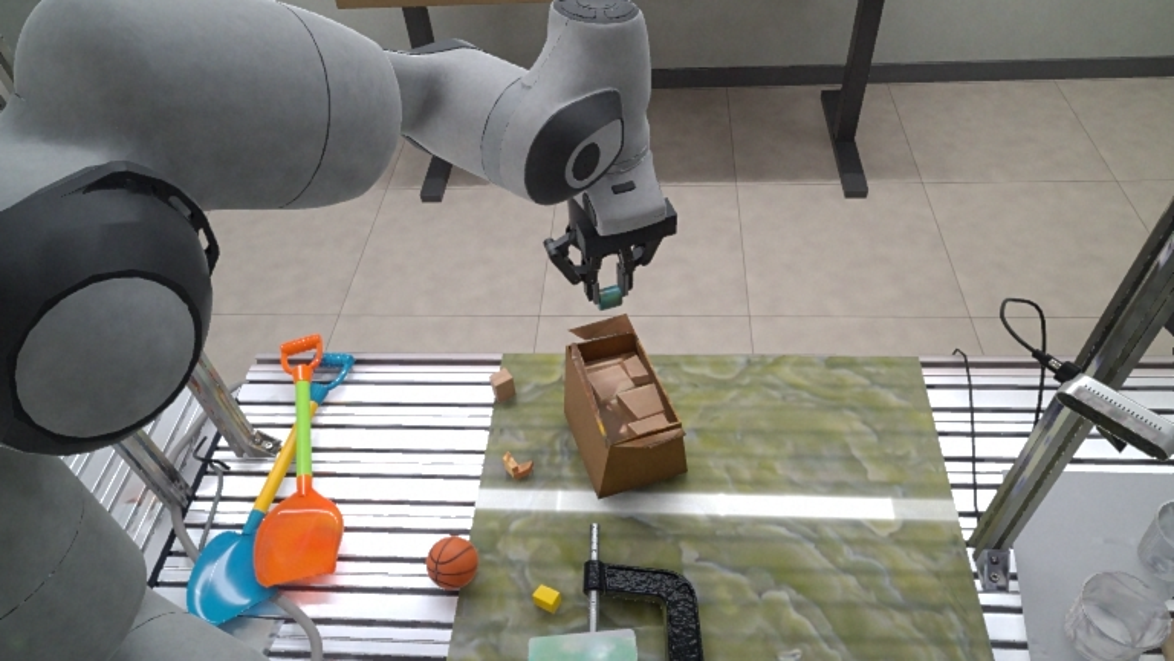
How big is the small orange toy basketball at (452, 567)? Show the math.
Physical span ≈ 6.0 cm
Opposite edges: (452, 535), (452, 589)
Span in the image = 589 − 535 = 54 px
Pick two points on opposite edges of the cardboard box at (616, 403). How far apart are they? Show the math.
Physical span ≈ 21.9 cm
Opposite edges: (586, 324), (648, 483)
Span in the image = √((648 − 586)² + (483 − 324)²) = 171 px
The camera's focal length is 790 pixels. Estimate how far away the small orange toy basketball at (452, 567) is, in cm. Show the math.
Distance from the camera = focal length × physical span / span in the image = 790 × 6.0 / 54 = 87.8 cm
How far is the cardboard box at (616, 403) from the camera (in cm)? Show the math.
Distance from the camera = focal length × physical span / span in the image = 790 × 21.9 / 171 = 101.2 cm
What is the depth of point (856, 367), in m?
1.140
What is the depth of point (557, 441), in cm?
108.8
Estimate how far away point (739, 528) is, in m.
0.982
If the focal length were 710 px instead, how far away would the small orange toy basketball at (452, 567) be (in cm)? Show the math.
Distance from the camera = focal length × physical span / span in the image = 710 × 6.0 / 54 = 78.9 cm
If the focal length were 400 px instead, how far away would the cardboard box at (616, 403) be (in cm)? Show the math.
Distance from the camera = focal length × physical span / span in the image = 400 × 21.9 / 171 = 51.2 cm
